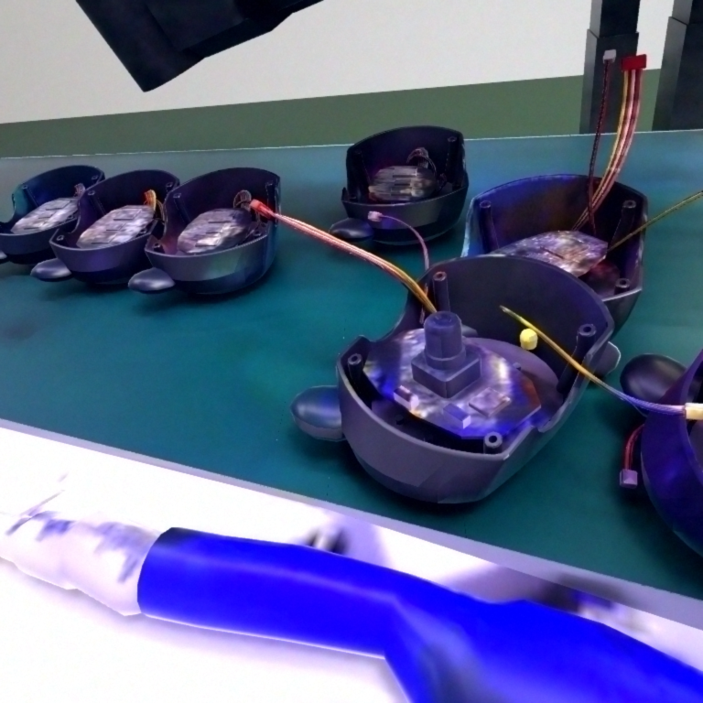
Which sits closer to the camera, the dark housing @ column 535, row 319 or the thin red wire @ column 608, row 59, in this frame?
The dark housing
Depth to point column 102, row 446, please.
Around 224 millimetres
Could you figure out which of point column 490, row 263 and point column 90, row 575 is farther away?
Point column 490, row 263
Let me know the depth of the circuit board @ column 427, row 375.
Around 182 millimetres
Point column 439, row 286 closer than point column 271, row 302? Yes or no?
Yes
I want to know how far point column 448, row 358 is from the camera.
Around 177 millimetres
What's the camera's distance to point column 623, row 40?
Around 640 millimetres
